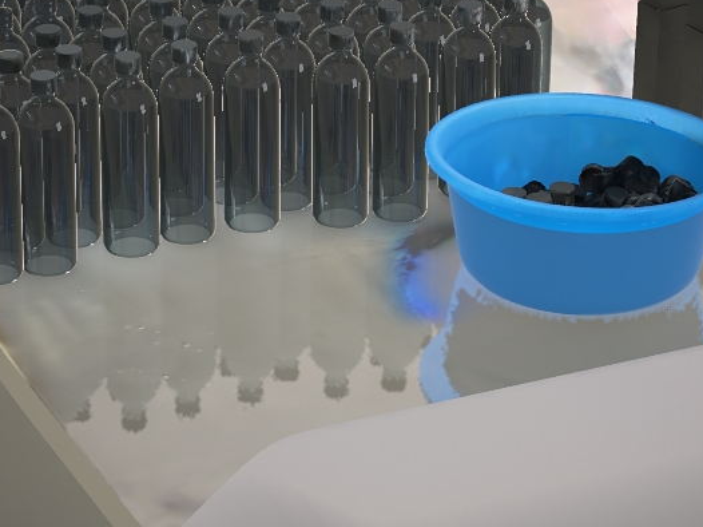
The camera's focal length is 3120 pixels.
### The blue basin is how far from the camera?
3.25 m.

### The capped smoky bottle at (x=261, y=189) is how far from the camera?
3.42 m.

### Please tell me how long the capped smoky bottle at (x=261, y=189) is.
0.20 m.

